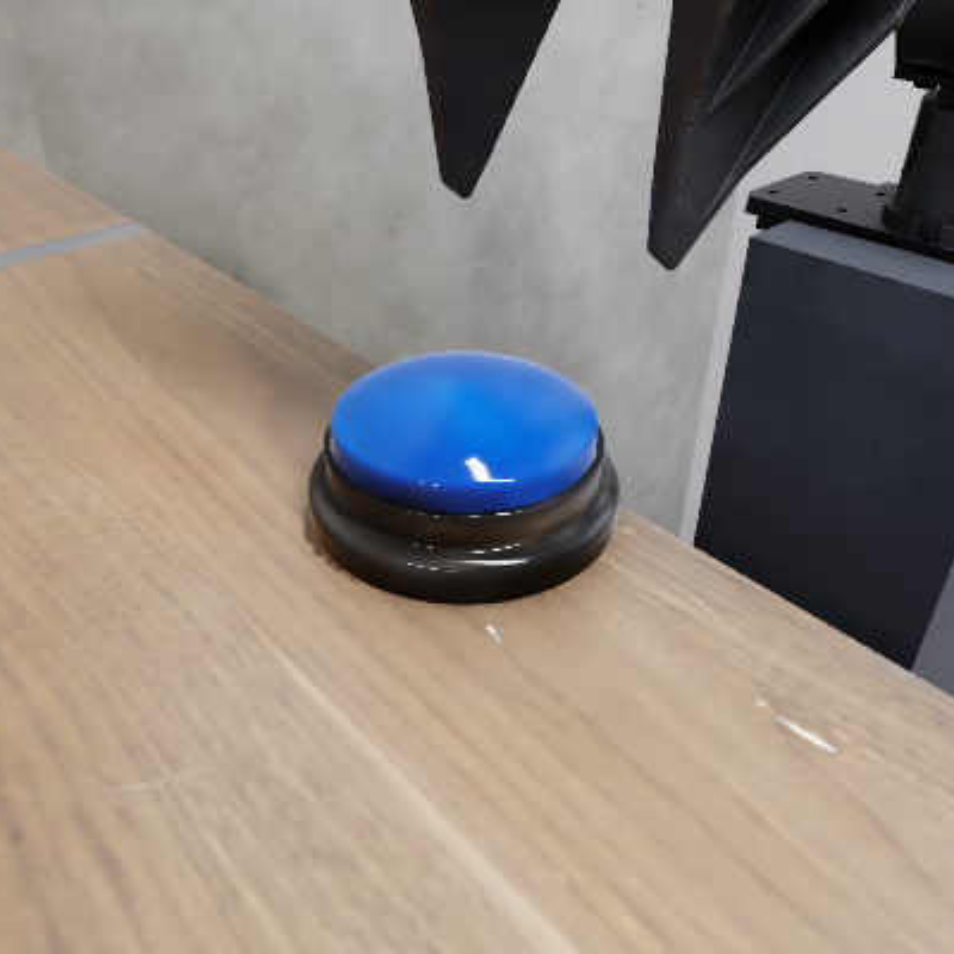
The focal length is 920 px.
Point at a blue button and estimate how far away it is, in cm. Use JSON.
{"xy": [389, 473], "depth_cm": 22.8}
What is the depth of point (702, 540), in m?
0.57
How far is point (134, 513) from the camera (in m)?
0.27
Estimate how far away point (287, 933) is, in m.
0.16
